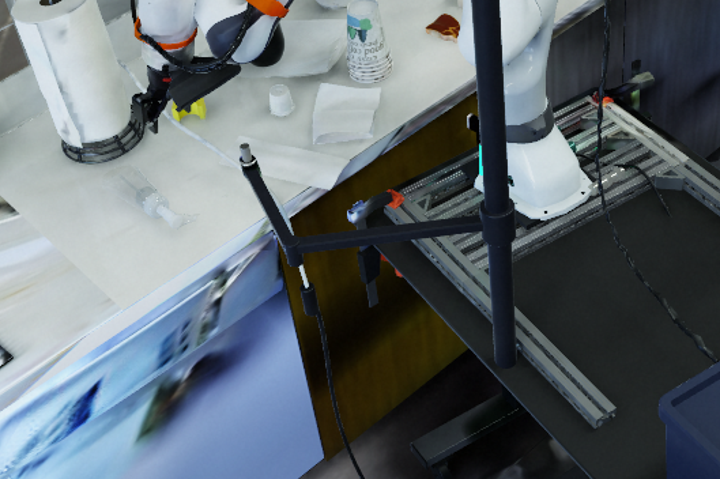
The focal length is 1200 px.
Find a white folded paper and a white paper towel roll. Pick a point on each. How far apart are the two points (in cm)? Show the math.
White folded paper: pixel (355, 123), depth ~ 222.8 cm
White paper towel roll: pixel (68, 64), depth ~ 214.5 cm
Difference in the image plane ~ 52.6 cm
Depth difference = 222.8 - 214.5 = 8.3 cm
Distance = sqrt(difference in the image plane**2 + depth difference**2) = sqrt(52.6**2 + 8.3**2) = 53.3 cm
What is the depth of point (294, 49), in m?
2.467
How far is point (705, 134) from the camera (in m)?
3.112
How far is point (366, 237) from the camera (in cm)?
170.9
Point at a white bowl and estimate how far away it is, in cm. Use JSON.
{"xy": [335, 2], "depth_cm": 253.9}
